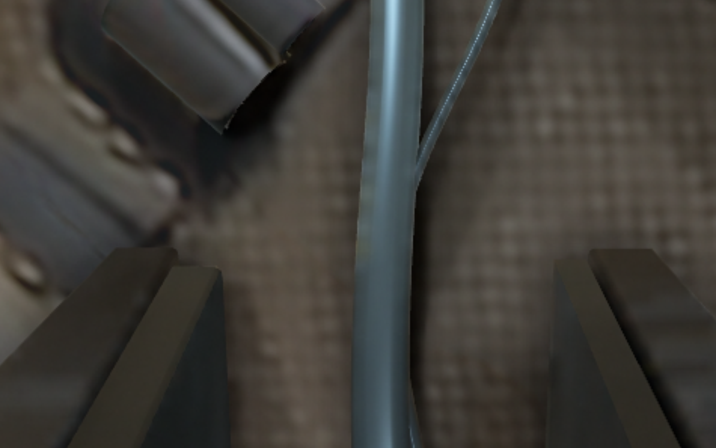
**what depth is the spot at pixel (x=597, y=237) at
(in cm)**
Its depth is about 7.5 cm.

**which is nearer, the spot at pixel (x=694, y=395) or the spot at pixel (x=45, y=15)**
The spot at pixel (x=694, y=395) is nearer.

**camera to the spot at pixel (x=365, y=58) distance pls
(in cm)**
7.5 cm or so.

